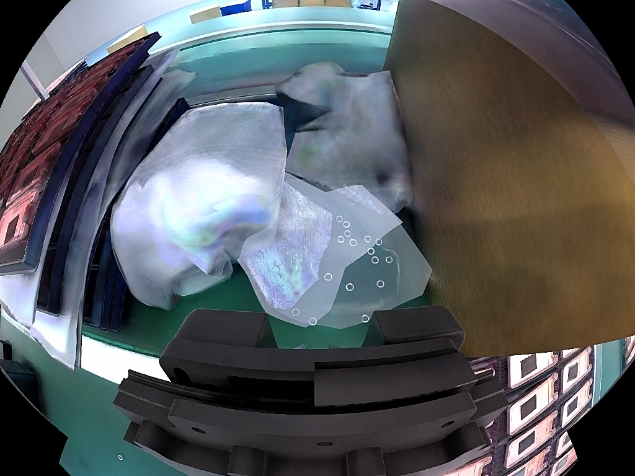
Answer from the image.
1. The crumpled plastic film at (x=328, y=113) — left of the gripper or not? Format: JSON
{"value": false}
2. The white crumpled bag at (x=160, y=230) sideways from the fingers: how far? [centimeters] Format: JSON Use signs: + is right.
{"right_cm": -11.3}
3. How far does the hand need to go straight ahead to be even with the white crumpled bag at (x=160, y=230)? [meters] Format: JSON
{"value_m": 0.028}
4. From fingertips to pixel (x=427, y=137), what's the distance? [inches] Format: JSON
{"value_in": 8.3}
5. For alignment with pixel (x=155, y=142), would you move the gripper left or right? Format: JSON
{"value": "left"}
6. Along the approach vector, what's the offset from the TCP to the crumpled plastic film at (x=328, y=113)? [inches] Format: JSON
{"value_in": 7.7}
